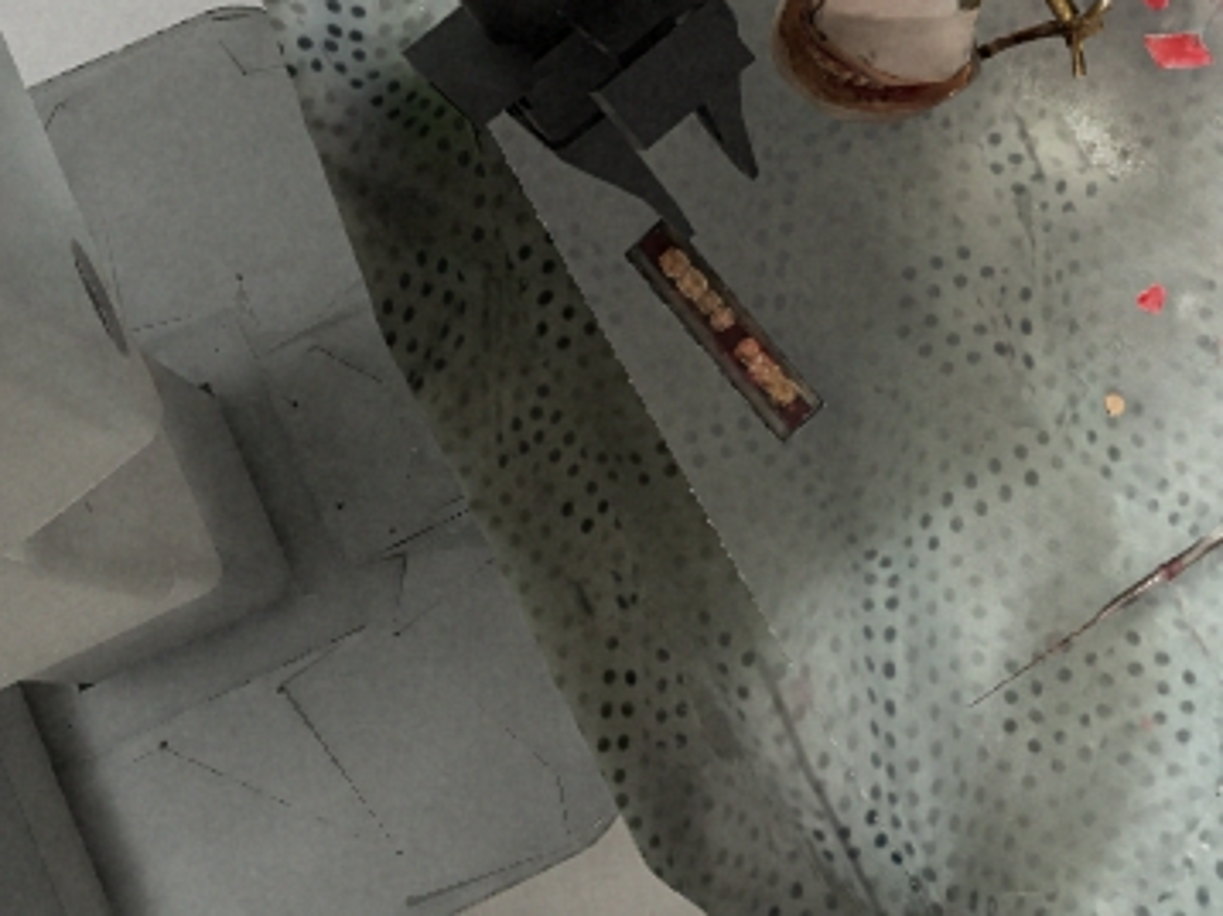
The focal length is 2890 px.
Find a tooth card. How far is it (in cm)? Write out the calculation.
Location: (756, 370)
Edges: (645, 235), (802, 423)
Span in pixels = √((802 − 645)² + (423 − 235)²) = 245 px
True span ≈ 8.6 cm
Depth = focal length × true span / span in pixels = 2890 × 8.6 / 245 = 101.4 cm
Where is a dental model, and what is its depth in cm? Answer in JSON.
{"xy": [889, 59], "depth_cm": 96.8}
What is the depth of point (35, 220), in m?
0.64
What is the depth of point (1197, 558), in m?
1.01
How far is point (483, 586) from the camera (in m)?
1.54
